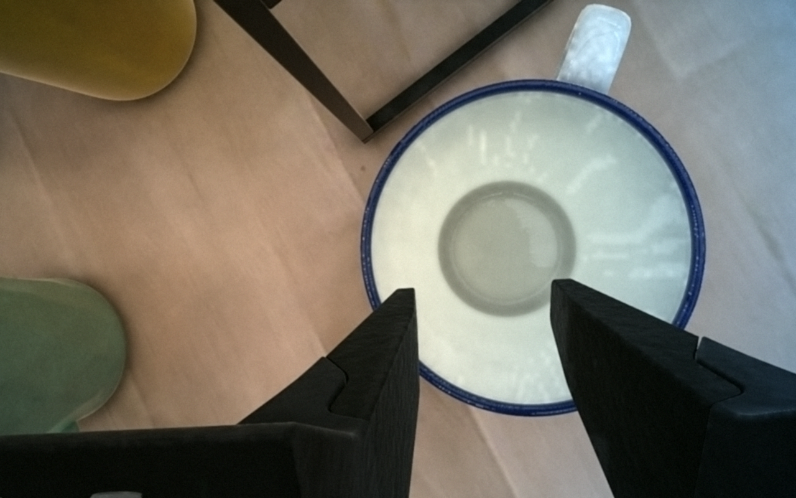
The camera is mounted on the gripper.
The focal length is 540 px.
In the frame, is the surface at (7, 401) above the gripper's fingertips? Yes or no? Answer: No.
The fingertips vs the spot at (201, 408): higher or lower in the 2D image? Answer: Higher.
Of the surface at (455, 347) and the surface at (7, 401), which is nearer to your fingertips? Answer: The surface at (455, 347).
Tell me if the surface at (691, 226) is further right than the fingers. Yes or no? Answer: Yes.
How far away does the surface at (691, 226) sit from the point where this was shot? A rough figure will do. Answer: 5in.
